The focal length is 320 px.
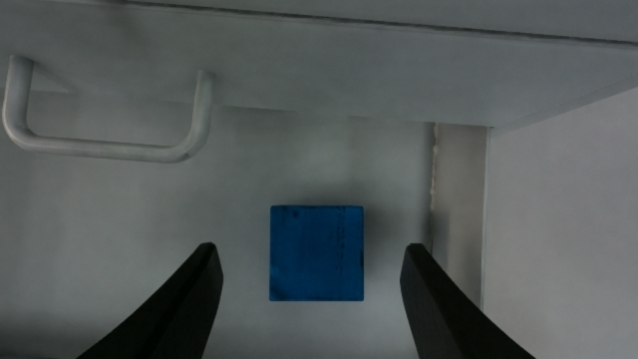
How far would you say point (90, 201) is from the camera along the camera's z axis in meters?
0.208

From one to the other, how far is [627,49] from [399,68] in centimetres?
5.2

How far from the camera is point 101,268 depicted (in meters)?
0.205

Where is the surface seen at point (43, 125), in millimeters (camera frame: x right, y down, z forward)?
(-184, -36, 211)

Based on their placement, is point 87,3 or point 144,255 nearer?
point 87,3

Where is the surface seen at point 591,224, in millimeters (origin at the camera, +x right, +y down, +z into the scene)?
(207, 34, 240)

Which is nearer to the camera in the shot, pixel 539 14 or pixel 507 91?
pixel 539 14

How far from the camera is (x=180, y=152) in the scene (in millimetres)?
103

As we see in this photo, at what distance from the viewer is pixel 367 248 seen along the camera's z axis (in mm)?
208

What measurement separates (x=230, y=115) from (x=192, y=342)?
150mm

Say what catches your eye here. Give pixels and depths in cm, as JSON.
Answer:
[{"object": "blue block", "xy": [314, 249], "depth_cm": 16.0}]

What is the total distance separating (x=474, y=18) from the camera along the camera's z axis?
0.215 feet

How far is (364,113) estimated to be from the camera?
0.140 metres

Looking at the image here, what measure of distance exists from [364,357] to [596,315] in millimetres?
181

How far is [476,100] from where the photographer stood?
0.113 meters

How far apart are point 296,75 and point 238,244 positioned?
0.449 ft

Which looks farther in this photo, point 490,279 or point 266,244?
point 490,279

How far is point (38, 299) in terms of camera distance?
0.668ft
